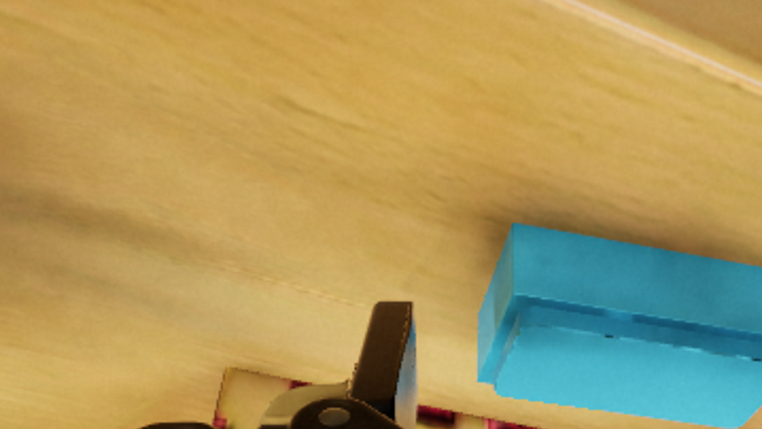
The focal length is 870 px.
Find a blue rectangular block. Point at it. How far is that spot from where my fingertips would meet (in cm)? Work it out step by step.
Where the fingertips would meet: at (637, 319), depth ≈ 16.9 cm
Blue rectangular block: at (625, 294), depth ≈ 17.4 cm
Forward = object depth − fingertip depth = 17.4 − 16.9 = 0.5 cm
Right of the fingertips ≈ -0.2 cm
Down from the fingertips ≈ -0.5 cm
Total distance = √(forward² + right² + down²) = √(0.5² + (-0.2)² + (-0.5)²) = 0.7 cm
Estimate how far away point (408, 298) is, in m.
0.200
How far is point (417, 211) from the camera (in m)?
0.178
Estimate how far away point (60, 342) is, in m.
0.216
